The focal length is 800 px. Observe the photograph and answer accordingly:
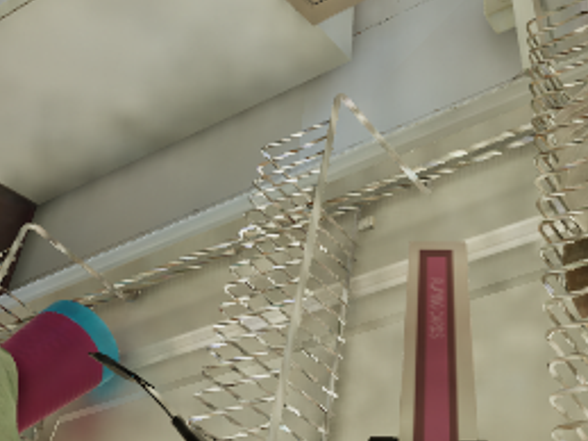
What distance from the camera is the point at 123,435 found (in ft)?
2.13

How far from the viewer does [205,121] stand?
59.33 inches

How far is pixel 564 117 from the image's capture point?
40.8 centimetres

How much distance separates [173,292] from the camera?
72.3 cm

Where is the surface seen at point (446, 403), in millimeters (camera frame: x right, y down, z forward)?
(36, 43, 188)

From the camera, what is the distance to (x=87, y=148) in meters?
1.60

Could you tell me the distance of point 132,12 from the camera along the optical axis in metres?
1.30

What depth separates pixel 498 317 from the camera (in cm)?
47.9

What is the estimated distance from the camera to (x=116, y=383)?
0.71 meters

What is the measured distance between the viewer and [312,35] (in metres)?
1.30
